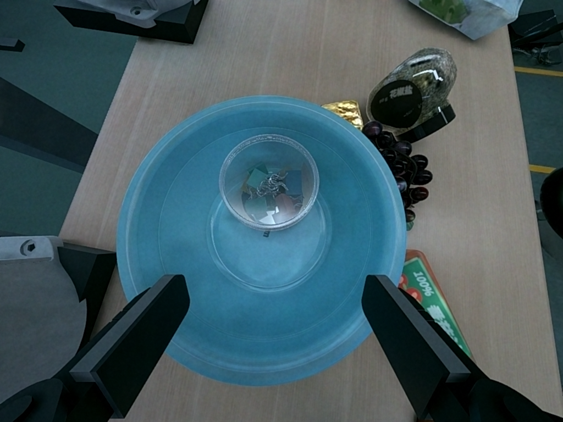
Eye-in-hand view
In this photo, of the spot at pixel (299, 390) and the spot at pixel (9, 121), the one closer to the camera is the spot at pixel (299, 390).
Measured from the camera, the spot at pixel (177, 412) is 173mm away.
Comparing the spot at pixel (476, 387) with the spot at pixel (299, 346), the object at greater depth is the spot at pixel (299, 346).
